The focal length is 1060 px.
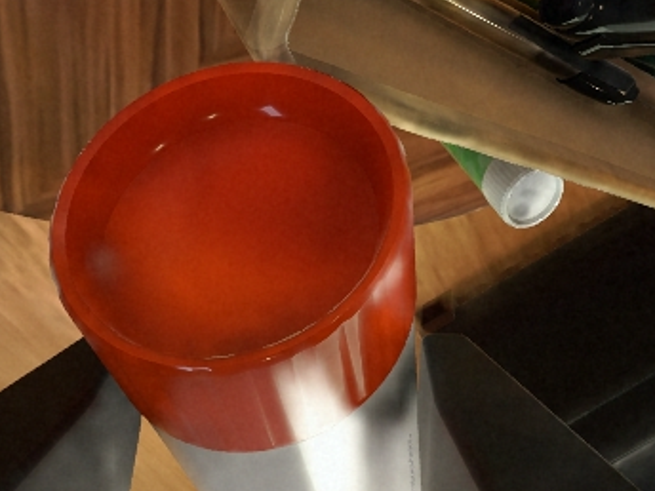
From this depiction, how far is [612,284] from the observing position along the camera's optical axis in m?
1.719

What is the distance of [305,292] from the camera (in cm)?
7.8

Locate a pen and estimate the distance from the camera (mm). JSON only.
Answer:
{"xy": [473, 12], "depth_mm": 256}

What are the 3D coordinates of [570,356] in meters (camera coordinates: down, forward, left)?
(0.175, 1.657, -0.380)

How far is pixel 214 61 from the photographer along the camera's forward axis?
1.004ft

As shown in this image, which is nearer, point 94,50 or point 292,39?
point 292,39

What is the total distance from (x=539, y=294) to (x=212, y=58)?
1.523 metres

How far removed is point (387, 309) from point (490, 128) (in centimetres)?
14.7

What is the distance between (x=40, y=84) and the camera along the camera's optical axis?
29.2cm

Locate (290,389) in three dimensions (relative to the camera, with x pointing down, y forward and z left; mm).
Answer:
(10, 74, 3)

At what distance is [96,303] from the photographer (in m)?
0.076

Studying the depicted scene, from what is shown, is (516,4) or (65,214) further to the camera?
(516,4)

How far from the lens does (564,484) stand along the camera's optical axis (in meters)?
0.069

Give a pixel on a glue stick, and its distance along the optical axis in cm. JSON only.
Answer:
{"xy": [242, 337], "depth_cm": 7.6}

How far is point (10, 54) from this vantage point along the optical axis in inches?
11.17

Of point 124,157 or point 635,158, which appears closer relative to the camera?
point 124,157

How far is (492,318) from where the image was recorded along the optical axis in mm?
1780

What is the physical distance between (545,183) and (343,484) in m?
0.197
